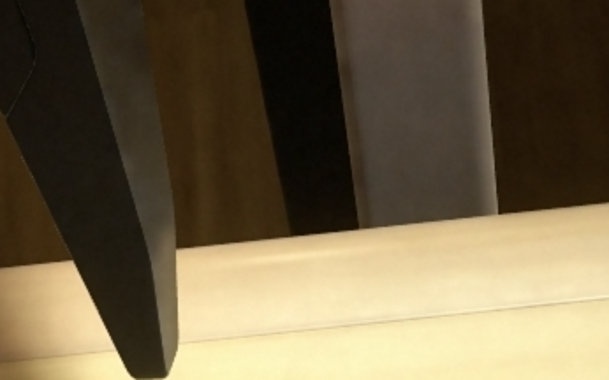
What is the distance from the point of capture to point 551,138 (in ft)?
4.854

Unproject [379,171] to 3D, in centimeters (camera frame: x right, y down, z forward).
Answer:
(1.6, -0.4, 70.4)

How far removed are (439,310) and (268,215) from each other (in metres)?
0.909

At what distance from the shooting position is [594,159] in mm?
1472

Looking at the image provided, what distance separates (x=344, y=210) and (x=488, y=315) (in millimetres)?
655

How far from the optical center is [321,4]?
1.095 m

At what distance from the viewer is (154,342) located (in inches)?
13.60

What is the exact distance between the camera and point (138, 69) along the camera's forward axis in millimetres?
351

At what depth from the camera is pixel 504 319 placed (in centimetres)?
56.2

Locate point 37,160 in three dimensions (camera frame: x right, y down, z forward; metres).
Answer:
(-0.028, -0.003, 0.335)

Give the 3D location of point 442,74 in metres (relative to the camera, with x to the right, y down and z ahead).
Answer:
(0.029, -0.024, 0.681)

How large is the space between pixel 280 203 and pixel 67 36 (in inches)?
45.17

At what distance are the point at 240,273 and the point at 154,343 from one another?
0.227 m

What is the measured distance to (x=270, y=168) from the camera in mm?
1484

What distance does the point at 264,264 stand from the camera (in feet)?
1.881

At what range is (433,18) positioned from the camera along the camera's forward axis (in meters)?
0.668
